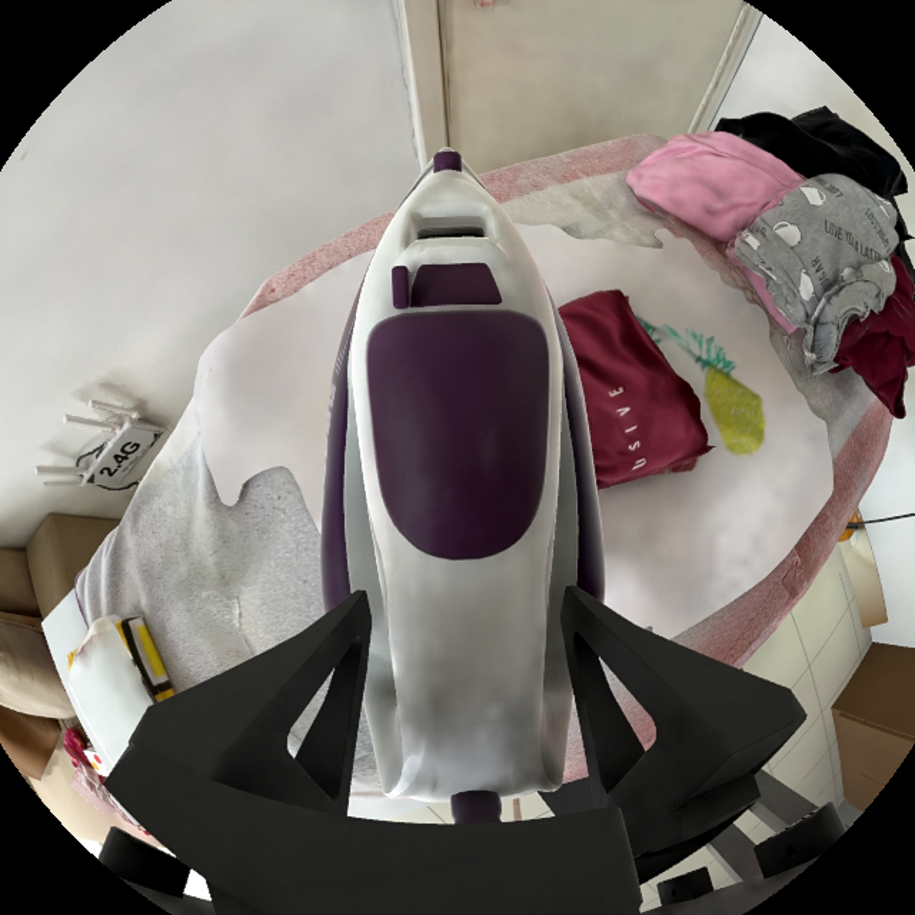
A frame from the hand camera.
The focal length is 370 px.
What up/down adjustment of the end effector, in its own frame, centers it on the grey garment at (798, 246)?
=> Up by 202 millimeters
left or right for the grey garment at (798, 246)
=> Right
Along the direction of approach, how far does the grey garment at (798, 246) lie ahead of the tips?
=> Roughly 189 millimeters
